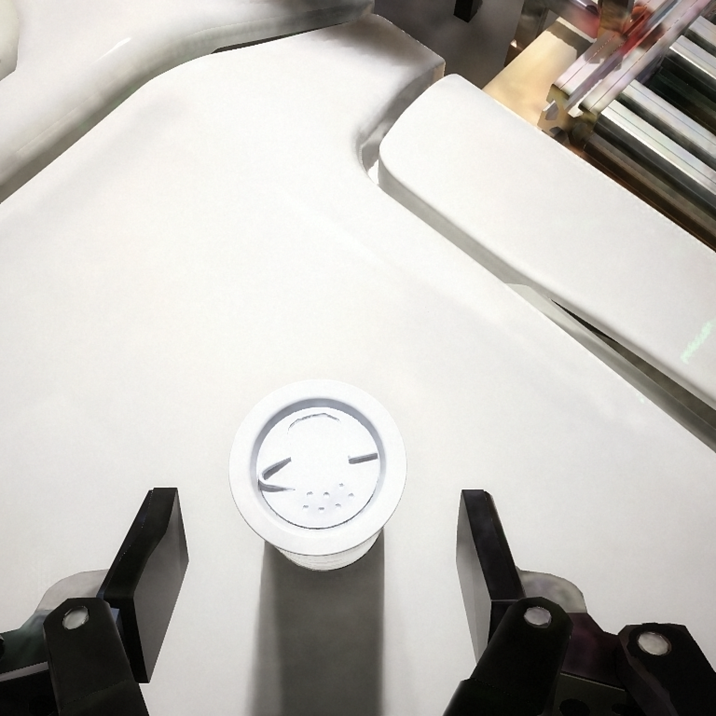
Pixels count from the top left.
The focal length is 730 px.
[INFO] distance camera to the small white cylinder shaker (centimeters): 17.0
[INFO] width across the small white cylinder shaker (centimeters): 4.1
